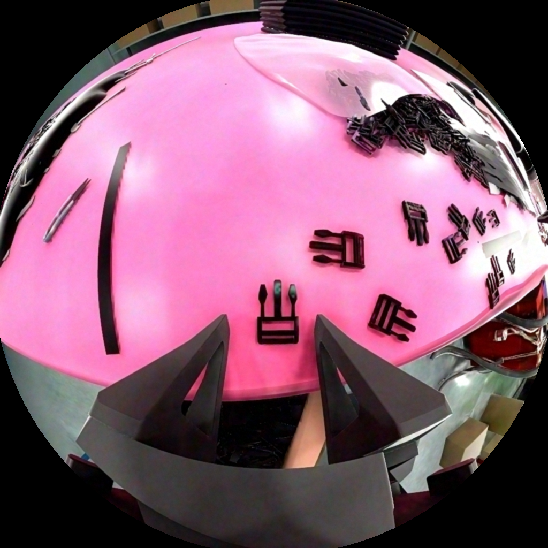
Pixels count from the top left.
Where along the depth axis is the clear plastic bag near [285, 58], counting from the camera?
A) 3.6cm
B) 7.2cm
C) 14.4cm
C
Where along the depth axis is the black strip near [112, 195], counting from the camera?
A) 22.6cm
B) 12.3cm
B
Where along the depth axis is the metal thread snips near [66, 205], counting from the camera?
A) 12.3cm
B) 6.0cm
A
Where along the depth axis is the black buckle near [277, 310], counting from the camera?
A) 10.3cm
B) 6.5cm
A
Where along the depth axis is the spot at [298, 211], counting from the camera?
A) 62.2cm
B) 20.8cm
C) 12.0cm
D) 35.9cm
C
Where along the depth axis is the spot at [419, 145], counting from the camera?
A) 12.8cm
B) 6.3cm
A
